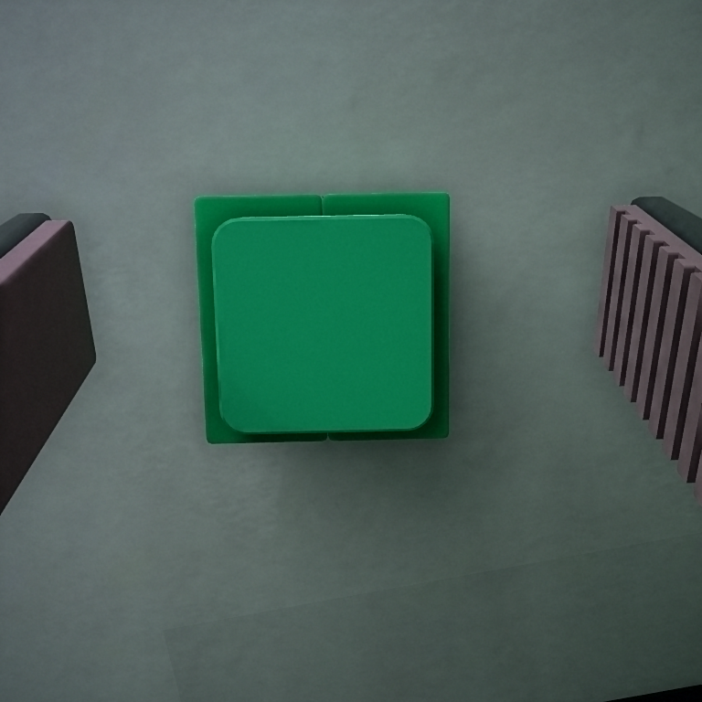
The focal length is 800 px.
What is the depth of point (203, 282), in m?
0.100
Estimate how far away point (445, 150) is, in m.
0.136
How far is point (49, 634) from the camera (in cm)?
15.0
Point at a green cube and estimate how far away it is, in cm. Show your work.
Position in the image: (282, 281)
Opposite edges: (200, 320), (449, 315)
Apparent size = √((449 − 200)² + (320 − 315)²) = 249 px
True size ≈ 3.2 cm
Distance = focal length × true size / apparent size = 800 × 3.2 / 249 = 10.3 cm
